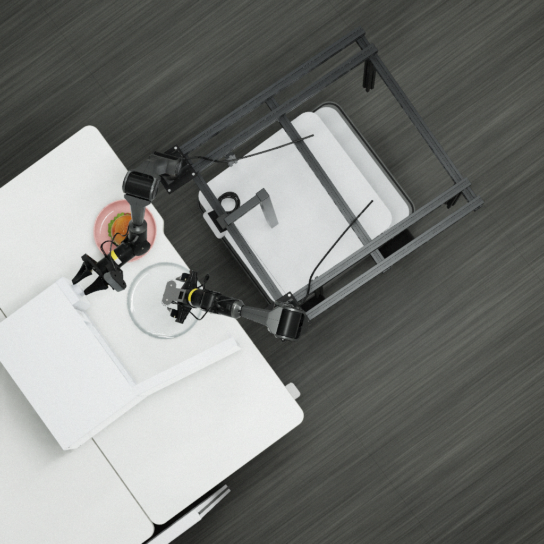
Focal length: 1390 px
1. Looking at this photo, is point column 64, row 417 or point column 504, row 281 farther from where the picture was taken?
point column 504, row 281
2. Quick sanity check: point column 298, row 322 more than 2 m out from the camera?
yes
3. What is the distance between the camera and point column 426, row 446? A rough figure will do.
5.2 m
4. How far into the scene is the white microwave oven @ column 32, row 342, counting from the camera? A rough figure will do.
4.3 m
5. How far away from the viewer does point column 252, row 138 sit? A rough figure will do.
5.3 m
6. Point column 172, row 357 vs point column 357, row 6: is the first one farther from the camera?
no
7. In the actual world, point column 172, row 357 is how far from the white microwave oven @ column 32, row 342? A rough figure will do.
0.5 m
